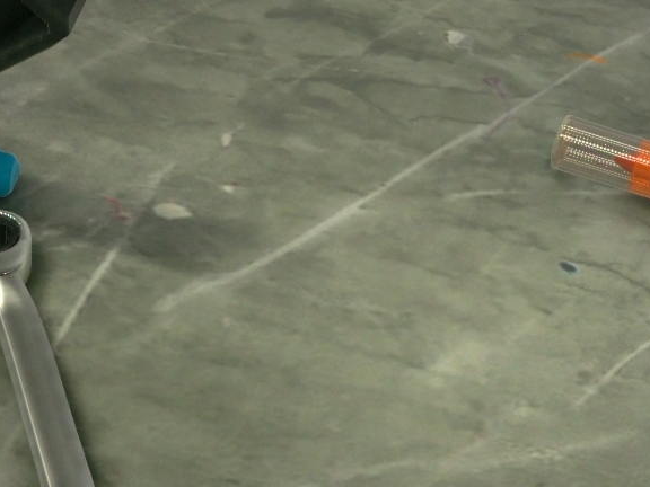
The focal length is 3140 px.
**If you measured from the camera, would the spot at <525, 481> or the spot at <146, 34> be closer?**
Of the spot at <525, 481> and the spot at <146, 34>, the camera is closer to the spot at <525, 481>.

**does the marker cap at <617, 166> sit further than 23 inches away from the lens
(Y/N)**
Y

**The spot at <198, 401> — depth? A rough figure will do.**
From the viewpoint of this photo, the spot at <198, 401> is 27 inches away.

**Can you tell how far the spot at <448, 403> is from the camera? A rough figure will do.**
Seen from the camera, the spot at <448, 403> lies at a depth of 27 inches.

**Please report the distance between the lens and the spot at <617, 266>. A rough figure will do.**
In camera coordinates, the spot at <617, 266> has a depth of 28 inches.

**Depth to the spot at <103, 200>, please. A rough figure will do.**
The spot at <103, 200> lies at roughly 28 inches from the camera.

**how far away is the spot at <404, 366> from the camera in this shot
A rough figure will do.**
Measured from the camera, the spot at <404, 366> is 27 inches away.

